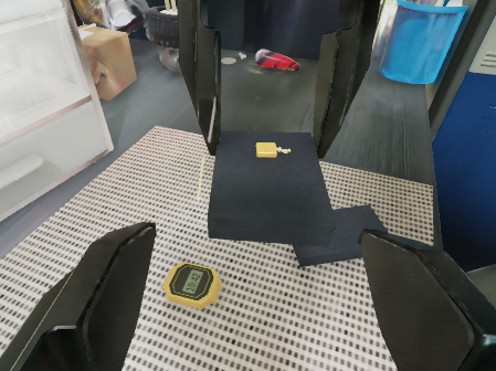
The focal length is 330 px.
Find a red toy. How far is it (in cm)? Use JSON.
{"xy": [271, 61], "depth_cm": 51.8}
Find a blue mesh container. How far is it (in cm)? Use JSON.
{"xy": [425, 31], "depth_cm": 43.4}
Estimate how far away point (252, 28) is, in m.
0.552
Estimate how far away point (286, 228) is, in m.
0.119
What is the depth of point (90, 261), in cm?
7.3
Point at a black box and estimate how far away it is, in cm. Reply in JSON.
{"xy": [292, 198], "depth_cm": 12.6}
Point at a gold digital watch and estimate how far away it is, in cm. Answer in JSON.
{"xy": [207, 284], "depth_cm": 22.9}
